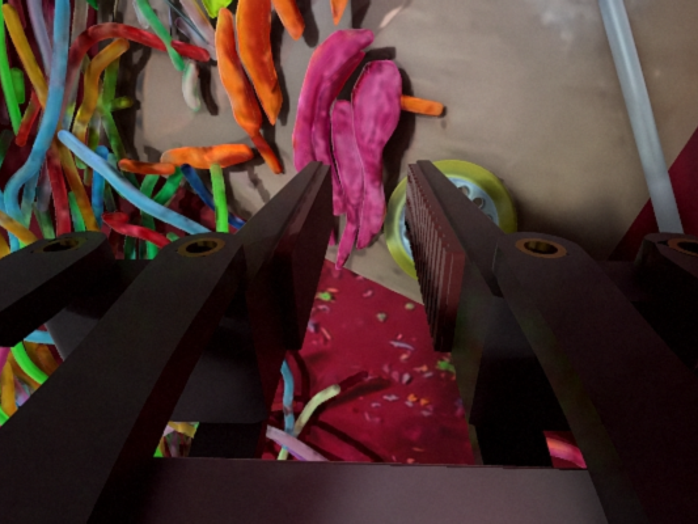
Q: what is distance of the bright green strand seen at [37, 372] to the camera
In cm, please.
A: 22.9 centimeters.
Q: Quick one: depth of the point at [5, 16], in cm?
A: 18.6 centimeters.
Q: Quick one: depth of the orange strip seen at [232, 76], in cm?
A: 18.2 centimeters.
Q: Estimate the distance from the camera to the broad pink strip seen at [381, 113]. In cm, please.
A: 16.4 centimeters.
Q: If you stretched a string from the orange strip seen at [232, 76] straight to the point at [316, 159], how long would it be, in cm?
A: 6.0 centimeters.
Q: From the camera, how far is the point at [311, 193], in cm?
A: 9.0 centimeters.
